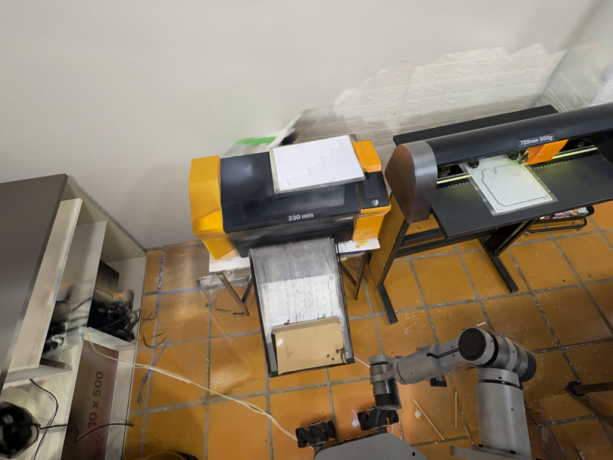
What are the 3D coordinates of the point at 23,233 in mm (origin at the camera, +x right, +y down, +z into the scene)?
(-1133, 16, 1233)

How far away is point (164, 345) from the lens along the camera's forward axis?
1768 millimetres

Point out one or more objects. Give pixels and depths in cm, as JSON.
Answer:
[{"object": "white sheet", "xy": [489, 200], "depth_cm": 107.9}, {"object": "dark grey cutting machine", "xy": [419, 156], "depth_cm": 99.5}]

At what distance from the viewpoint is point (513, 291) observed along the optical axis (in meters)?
1.816

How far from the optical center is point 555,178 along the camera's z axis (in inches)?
44.17

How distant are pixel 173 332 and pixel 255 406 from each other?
64.2 cm

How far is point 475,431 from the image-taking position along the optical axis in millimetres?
1496

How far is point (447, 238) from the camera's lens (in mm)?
1030

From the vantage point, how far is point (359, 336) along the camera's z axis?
1.750m

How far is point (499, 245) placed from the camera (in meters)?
1.889

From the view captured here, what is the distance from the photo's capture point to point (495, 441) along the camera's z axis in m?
0.562

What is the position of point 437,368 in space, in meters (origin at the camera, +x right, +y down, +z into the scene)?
(0.299, 0.315, 0.705)

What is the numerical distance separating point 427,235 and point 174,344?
1498 millimetres

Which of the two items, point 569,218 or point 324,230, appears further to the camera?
point 569,218

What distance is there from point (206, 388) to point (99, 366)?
535 millimetres

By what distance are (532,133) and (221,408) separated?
5.941 feet

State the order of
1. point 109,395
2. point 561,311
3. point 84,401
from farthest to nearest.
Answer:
point 561,311
point 109,395
point 84,401

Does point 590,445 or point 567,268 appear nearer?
point 590,445
